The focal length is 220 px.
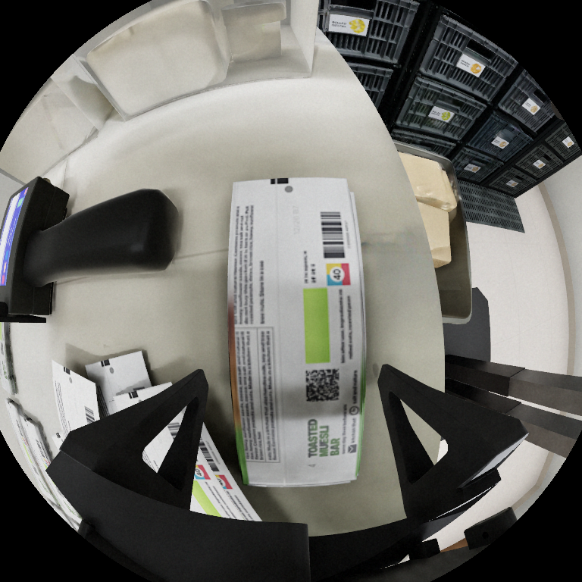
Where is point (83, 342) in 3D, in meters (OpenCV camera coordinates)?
(-0.198, 0.049, 0.143)

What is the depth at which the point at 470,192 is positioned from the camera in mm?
984

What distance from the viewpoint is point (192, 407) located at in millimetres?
91

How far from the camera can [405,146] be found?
1.463 ft

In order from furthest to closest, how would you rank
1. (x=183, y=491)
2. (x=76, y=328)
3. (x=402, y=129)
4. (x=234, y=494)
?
1. (x=402, y=129)
2. (x=76, y=328)
3. (x=234, y=494)
4. (x=183, y=491)

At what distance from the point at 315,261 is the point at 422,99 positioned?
3.134 feet

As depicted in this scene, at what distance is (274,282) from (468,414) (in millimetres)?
113

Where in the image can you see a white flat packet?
(282, 276)

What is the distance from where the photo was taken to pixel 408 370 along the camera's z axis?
0.138 m

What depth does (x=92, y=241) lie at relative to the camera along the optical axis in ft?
0.331

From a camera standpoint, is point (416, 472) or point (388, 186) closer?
point (416, 472)

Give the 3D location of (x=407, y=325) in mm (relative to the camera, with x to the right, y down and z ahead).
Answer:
(83, 25, 143)

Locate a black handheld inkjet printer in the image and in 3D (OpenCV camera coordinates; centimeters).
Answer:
(146,246), at (-8.4, -2.6, 10.9)

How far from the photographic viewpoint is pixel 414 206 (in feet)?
0.506

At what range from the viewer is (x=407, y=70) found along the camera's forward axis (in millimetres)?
411

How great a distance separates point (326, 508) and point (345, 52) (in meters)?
0.972

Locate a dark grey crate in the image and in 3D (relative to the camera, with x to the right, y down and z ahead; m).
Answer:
(380, 55), at (0.285, -0.746, 0.374)

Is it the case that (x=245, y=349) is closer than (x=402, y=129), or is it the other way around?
(x=245, y=349)

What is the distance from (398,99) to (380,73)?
148mm

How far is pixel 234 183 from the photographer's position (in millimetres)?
137
